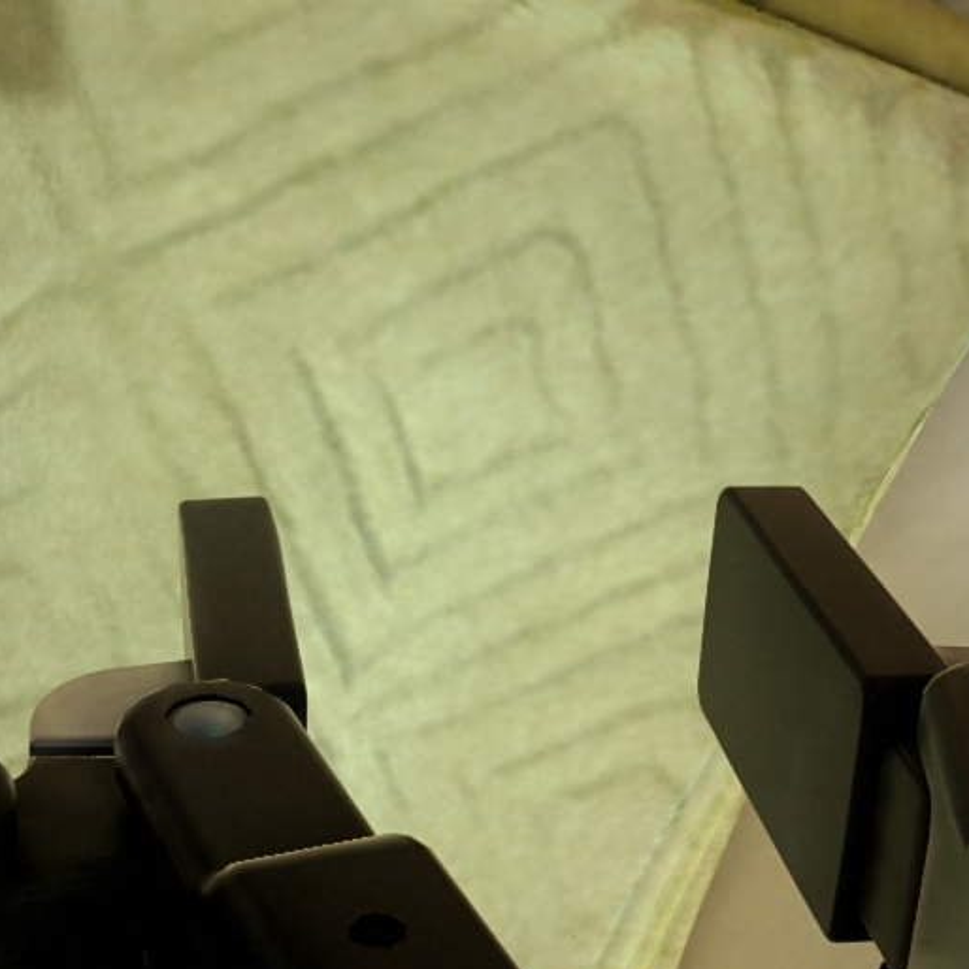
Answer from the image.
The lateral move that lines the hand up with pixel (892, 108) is 6.8 cm right.
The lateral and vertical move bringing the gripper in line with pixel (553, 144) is 2.4 cm right and 2.0 cm up.
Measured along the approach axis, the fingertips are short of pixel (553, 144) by 9.1 cm.
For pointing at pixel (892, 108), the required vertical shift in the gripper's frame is up.
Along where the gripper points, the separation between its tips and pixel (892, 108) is 9.3 cm.
